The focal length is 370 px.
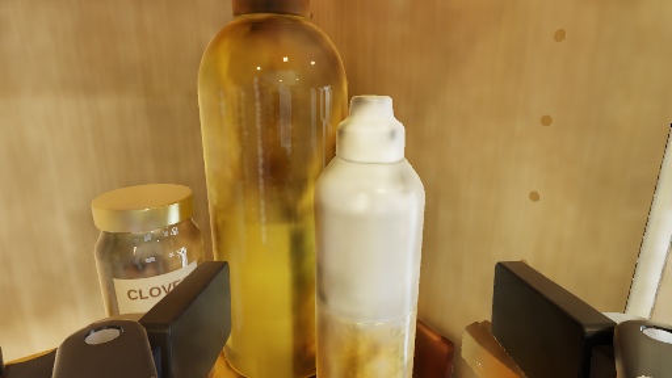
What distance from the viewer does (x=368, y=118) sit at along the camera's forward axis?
0.172 metres

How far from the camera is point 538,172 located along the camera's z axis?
6.15 inches

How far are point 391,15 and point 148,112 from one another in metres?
0.198

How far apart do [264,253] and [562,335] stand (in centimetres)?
17.8

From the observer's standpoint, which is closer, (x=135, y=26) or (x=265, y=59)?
(x=265, y=59)

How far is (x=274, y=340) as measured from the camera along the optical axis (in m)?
0.243

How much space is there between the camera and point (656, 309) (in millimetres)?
124

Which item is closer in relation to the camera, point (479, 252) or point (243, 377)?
point (479, 252)

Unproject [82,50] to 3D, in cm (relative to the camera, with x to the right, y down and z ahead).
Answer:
(-17.7, -9.7, 26.0)

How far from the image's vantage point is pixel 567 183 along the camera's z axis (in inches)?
5.78

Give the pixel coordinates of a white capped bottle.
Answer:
(382,202)

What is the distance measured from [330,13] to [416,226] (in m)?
0.177

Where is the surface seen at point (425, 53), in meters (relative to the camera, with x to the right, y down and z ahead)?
(0.048, -0.073, 0.199)

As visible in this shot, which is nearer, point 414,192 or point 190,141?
point 414,192

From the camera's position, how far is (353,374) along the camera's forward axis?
0.192 m

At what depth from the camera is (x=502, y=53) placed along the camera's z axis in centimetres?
16.2

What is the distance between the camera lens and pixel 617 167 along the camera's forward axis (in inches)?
5.19

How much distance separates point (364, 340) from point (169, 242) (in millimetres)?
123
